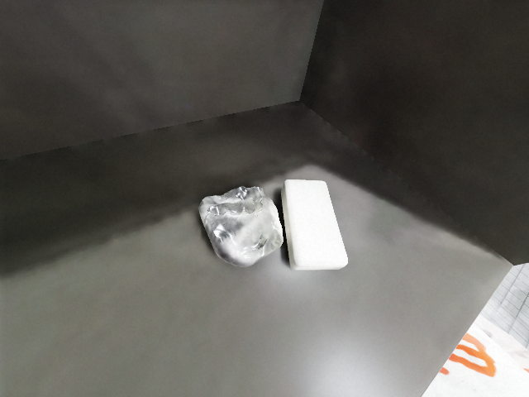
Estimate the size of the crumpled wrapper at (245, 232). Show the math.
Physical size ≈ 3.9 cm
Opposite edges: (231, 190), (255, 262)
Size in pixels = √((255 − 231)² + (262 − 190)²) = 76 px
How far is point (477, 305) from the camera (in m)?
0.080
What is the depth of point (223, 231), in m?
0.076
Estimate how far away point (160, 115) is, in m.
0.131
